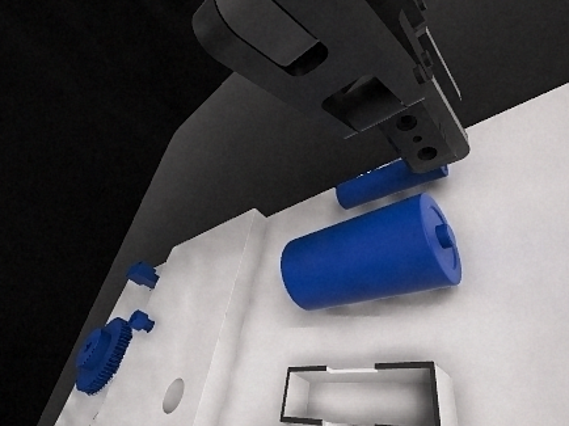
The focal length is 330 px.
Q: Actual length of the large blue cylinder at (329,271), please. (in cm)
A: 6.3 centimetres
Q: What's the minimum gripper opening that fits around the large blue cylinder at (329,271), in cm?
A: 3.1 centimetres
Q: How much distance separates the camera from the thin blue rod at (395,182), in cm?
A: 15.2 centimetres
